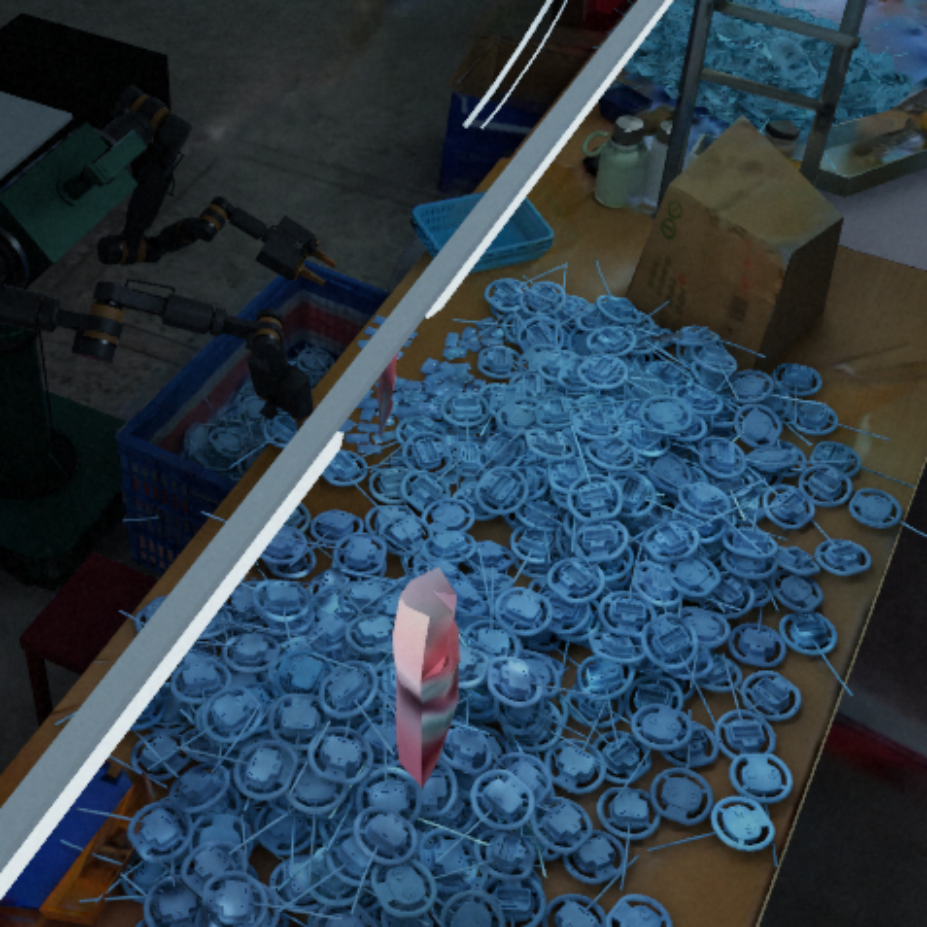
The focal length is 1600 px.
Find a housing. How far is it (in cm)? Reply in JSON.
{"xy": [570, 826], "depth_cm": 259.5}
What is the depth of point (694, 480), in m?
3.163
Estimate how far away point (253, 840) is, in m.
2.585
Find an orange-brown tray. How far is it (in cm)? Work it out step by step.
Pixel: (67, 894)
Opposite edges: (75, 860), (116, 890)
Apparent size = sqrt((116 - 75)**2 + (890 - 860)**2) = 51 px
Real size ~ 8.1 cm
Depth = focal length * real size / apparent size = 1600 * 8.1 / 51 = 254.1 cm
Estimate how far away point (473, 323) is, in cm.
360.4
